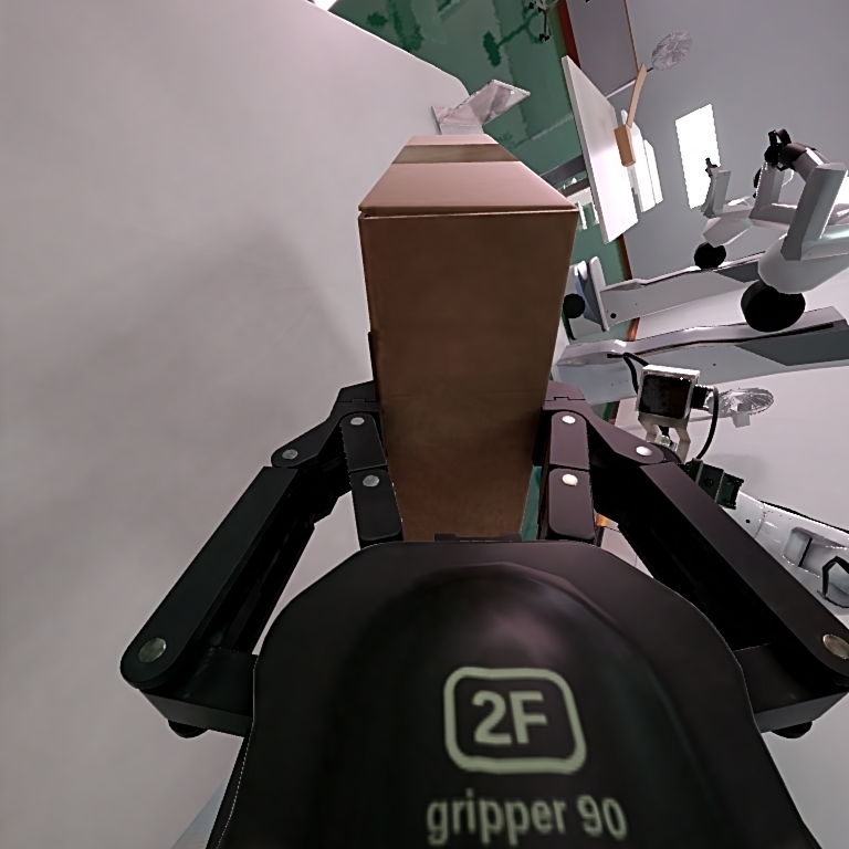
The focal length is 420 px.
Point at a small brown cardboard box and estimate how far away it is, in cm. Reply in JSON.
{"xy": [443, 397], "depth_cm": 12.8}
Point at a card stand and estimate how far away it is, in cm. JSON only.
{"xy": [472, 112], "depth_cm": 69.5}
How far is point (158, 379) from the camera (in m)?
0.285
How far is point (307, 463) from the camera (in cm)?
10.8
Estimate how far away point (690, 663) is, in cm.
6.2
